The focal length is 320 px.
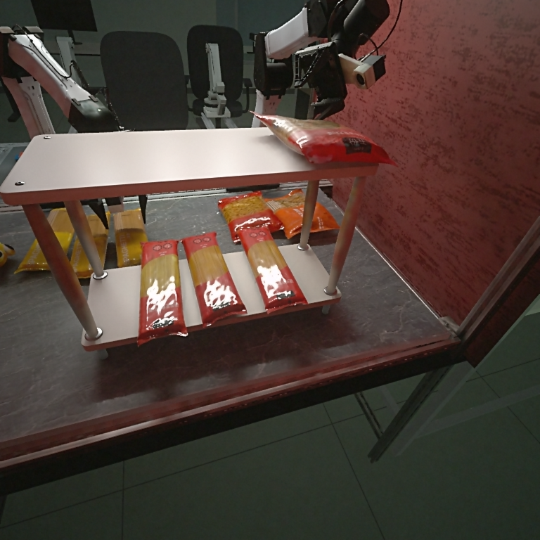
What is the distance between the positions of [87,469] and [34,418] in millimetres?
124

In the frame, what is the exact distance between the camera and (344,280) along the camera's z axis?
2.653 feet

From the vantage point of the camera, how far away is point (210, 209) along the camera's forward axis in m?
1.027

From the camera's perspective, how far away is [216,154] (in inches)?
18.76

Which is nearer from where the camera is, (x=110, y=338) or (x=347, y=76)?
(x=110, y=338)

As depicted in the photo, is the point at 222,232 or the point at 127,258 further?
the point at 222,232

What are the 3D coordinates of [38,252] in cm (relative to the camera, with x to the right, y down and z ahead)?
(-56.6, -4.4, 77.4)

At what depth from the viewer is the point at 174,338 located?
2.093 ft

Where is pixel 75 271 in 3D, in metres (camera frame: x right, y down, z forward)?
(-0.449, 0.002, 0.733)

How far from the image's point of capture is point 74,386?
1.800ft

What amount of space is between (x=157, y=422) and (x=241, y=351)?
0.618ft

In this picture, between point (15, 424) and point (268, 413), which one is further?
point (268, 413)

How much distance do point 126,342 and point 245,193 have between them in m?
0.717

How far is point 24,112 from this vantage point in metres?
0.807

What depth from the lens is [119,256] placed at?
2.532 feet

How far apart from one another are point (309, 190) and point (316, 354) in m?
0.343

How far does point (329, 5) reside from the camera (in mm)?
604
